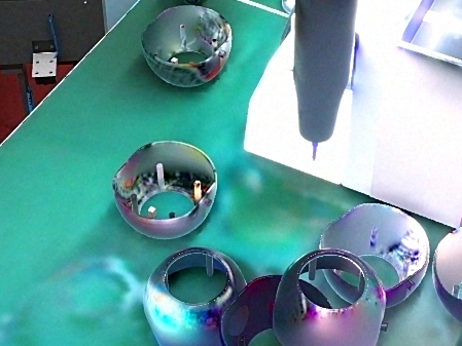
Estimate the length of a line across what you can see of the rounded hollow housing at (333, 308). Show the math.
True span ≈ 6.6 cm
Opposite edges: (273, 308), (384, 308)
Span in the image = 384 - 273 = 111 px
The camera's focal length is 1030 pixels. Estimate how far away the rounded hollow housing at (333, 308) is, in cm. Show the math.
Distance = focal length × true span / span in the image = 1030 × 6.6 / 111 = 61.2 cm
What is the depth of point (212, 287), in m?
0.70
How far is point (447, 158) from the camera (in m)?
0.69
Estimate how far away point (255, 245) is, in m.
0.72
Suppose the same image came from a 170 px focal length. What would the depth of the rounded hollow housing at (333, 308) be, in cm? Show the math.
Distance = focal length × true span / span in the image = 170 × 6.6 / 111 = 10.1 cm
